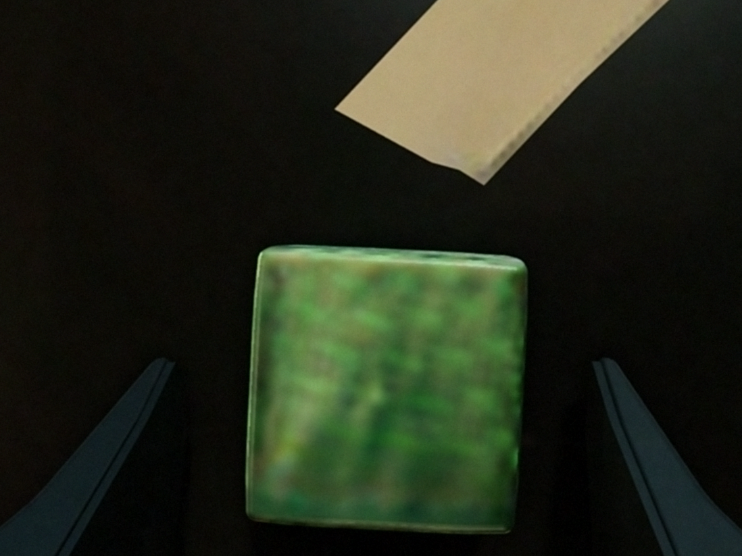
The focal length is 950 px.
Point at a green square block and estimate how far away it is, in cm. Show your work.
Position in the image: (404, 394)
Endpoints: (379, 530), (393, 249)
Size in pixels = √((393 − 379)² + (530 − 249)²) = 281 px
True size ≈ 3.0 cm
Depth = focal length × true size / size in pixels = 950 × 3.0 / 281 = 10.1 cm
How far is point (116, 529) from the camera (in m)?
0.099
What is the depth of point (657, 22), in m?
0.131
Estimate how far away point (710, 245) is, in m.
0.131
